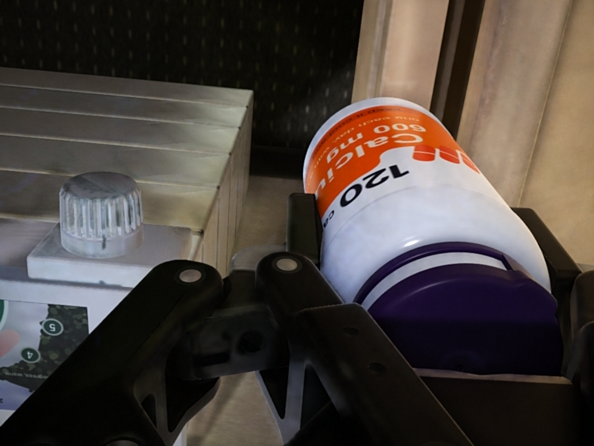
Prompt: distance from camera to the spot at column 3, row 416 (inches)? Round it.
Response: about 14 inches

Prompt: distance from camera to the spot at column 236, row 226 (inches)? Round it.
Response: about 25 inches

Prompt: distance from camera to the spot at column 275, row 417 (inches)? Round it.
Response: about 5 inches

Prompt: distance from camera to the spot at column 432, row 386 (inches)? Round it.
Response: about 4 inches

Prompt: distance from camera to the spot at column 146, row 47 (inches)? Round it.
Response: about 34 inches

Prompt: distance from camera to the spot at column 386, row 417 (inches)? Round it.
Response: about 3 inches

